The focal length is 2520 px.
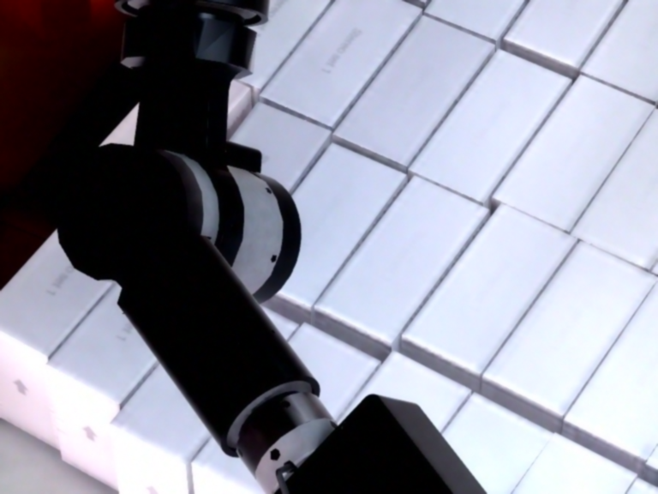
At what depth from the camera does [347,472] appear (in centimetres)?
103.6

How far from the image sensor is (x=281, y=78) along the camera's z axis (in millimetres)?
1395

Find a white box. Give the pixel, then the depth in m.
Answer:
(576,149), 1.360 m

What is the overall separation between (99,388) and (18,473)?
0.102m

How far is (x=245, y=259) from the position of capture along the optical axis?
1170 mm

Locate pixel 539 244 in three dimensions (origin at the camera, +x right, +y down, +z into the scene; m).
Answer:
(0.110, -0.001, 1.320)

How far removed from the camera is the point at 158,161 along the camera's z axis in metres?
1.131

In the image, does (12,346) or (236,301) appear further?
(12,346)

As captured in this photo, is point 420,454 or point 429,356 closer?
point 420,454

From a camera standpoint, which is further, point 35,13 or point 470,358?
point 35,13

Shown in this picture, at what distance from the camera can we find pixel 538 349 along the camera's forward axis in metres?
1.279

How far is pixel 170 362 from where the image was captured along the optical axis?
1.088m

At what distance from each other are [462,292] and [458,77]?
5.87 inches

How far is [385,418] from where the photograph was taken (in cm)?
103.0

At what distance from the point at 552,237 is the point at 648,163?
74 millimetres

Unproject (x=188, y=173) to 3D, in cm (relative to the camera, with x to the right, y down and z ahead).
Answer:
(-6.4, -3.3, 114.7)

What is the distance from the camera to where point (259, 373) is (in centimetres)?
106.4

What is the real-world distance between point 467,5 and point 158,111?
30.6 cm
